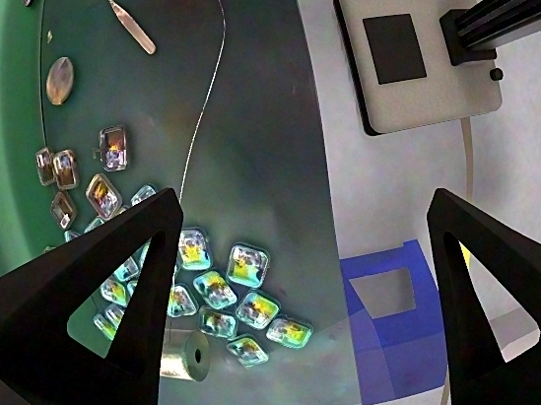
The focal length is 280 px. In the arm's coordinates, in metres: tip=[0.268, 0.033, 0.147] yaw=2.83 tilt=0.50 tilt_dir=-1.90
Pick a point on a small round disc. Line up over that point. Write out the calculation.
Small round disc: pixel (58, 80)
Spot straight below the gripper: (307, 157)
Error right in the image ≈ -0.287 m
Error up in the image ≈ 0.096 m
Image right, in the arm's axes = (cos(yaw), sin(yaw)) = (cos(2.83), sin(2.83)) = (-0.952, 0.307)
Image up, in the arm's axes = (-sin(yaw), cos(yaw)) = (-0.307, -0.952)
Move = error right × image right + error up × image up = -0.287 × (-0.952, 0.307) + 0.096 × (-0.307, -0.952) = (0.244, -0.180) m
Target = tip + move = (0.268, 0.033) + (0.244, -0.180) = (0.512, -0.147) m
Distance to move = √(0.244² + (-0.180)²) = 0.303 m
Already lined up (within 0.02 m)? 0.303 ≥ 0.02, so no
